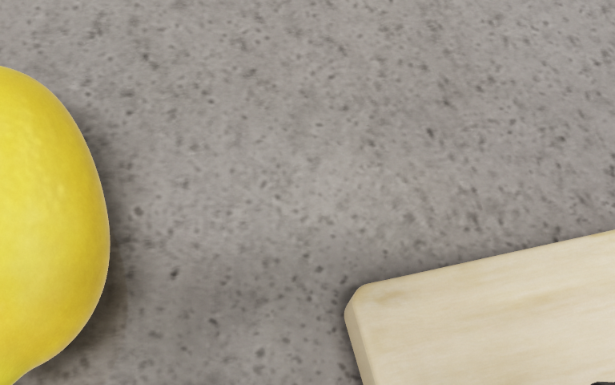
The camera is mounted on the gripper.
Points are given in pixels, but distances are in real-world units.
The direct distance between the point at [583, 379] and the point at [9, 172] works out to 16 cm.
The depth of the point at [267, 297] is 23 cm.
The distance of the point at [72, 196] from the point at [446, 274] is about 11 cm.
The depth of the point at [583, 379] is 21 cm.
